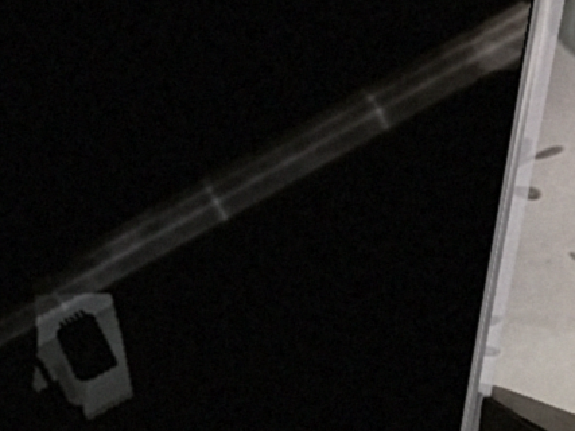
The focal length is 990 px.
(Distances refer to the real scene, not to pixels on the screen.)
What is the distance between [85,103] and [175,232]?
20 mm

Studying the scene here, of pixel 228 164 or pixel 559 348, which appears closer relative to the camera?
pixel 228 164

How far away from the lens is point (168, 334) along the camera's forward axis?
132 millimetres

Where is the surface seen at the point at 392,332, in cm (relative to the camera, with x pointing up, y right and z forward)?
(-1.6, 1.4, 13.5)

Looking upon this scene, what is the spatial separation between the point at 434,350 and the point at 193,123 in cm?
4.7

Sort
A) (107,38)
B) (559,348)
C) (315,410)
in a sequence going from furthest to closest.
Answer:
(559,348)
(315,410)
(107,38)

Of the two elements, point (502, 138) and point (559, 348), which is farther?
point (559, 348)

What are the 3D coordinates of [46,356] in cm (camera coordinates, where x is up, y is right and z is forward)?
(-1.9, -3.3, 13.3)

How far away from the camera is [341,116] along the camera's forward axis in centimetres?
12.0

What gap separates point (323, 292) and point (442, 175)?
0.072ft

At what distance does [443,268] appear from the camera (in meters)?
0.131

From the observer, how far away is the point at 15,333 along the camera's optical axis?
13.1cm

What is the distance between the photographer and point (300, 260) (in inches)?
5.06

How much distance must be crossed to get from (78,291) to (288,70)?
0.133ft

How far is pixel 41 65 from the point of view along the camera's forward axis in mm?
114

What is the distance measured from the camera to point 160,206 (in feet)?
0.405

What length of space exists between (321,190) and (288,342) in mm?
23

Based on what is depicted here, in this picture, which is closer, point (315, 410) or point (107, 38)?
point (107, 38)

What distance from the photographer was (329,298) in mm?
131

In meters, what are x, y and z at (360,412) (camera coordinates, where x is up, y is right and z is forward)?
(-0.028, 0.010, 0.141)

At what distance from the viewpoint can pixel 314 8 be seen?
0.372 ft

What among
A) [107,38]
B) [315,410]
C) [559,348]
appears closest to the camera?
[107,38]

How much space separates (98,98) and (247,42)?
19mm
